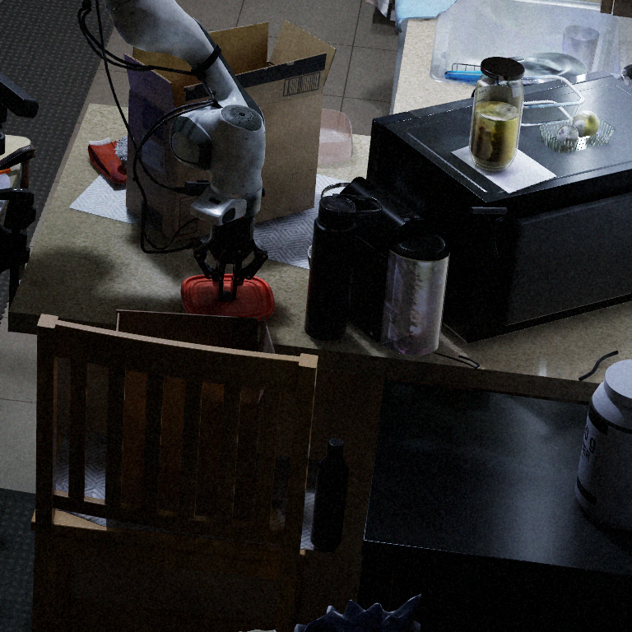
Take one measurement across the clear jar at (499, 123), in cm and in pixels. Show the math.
True size ≈ 8.2 cm
Edges: (471, 120), (519, 126)
Size in the image = √((519 − 471)² + (126 − 120)²) = 48 px
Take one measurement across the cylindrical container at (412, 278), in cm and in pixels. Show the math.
True size ≈ 10.1 cm
Edges: (384, 299), (443, 305)
Size in the image = √((443 − 384)² + (305 − 299)²) = 59 px
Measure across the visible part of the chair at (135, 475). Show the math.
True size ≈ 44.9 cm
Edges: (36, 472), (306, 481)
Size in the image = √((306 − 36)² + (481 − 472)²) = 270 px
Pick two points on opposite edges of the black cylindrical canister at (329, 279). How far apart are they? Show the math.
True size ≈ 7.4 cm
Edges: (308, 278), (352, 282)
Size in the image = √((352 − 308)² + (282 − 278)²) = 44 px
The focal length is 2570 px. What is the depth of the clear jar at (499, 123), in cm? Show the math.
Distance from the camera = focal length × true size / size in the image = 2570 × 8.2 / 48 = 439.0 cm
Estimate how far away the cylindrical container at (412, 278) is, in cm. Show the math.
Distance from the camera = focal length × true size / size in the image = 2570 × 10.1 / 59 = 439.9 cm
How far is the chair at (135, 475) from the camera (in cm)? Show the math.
Distance from the camera = focal length × true size / size in the image = 2570 × 44.9 / 270 = 427.4 cm
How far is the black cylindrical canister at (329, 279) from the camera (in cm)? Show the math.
Distance from the camera = focal length × true size / size in the image = 2570 × 7.4 / 44 = 432.2 cm
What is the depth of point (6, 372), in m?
5.838
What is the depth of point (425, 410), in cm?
430.0
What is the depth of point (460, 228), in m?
4.358
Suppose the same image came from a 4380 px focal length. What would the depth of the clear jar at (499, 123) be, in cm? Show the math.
Distance from the camera = focal length × true size / size in the image = 4380 × 8.2 / 48 = 748.2 cm
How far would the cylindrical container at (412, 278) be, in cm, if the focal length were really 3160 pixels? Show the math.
Distance from the camera = focal length × true size / size in the image = 3160 × 10.1 / 59 = 540.9 cm
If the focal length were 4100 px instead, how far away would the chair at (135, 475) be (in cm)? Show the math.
Distance from the camera = focal length × true size / size in the image = 4100 × 44.9 / 270 = 681.8 cm
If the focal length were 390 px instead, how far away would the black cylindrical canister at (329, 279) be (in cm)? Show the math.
Distance from the camera = focal length × true size / size in the image = 390 × 7.4 / 44 = 65.6 cm
